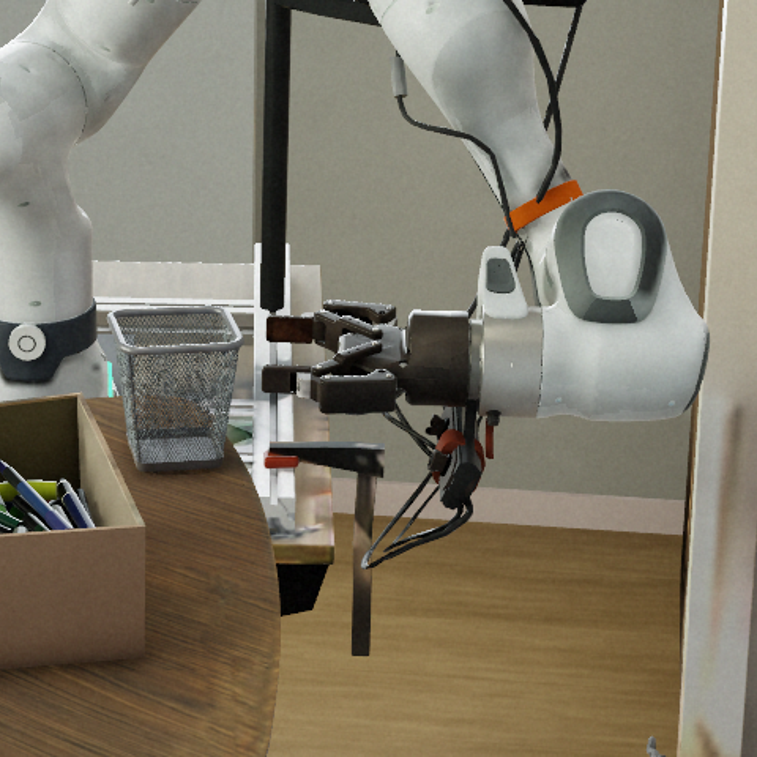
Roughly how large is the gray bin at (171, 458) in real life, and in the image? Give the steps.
True size ≈ 13.5 cm
Opposite edges: (174, 307), (185, 469)
Size in the image = √((185 − 174)² + (469 − 307)²) = 162 px
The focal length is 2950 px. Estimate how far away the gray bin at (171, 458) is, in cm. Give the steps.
Distance from the camera = focal length × true size ÷ size in the image = 2950 × 13.5 ÷ 162 = 245.8 cm
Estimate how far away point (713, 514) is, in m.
3.51
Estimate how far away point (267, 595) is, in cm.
213.6
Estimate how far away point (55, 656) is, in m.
2.02
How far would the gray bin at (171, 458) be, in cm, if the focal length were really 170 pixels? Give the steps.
Distance from the camera = focal length × true size ÷ size in the image = 170 × 13.5 ÷ 162 = 14.2 cm
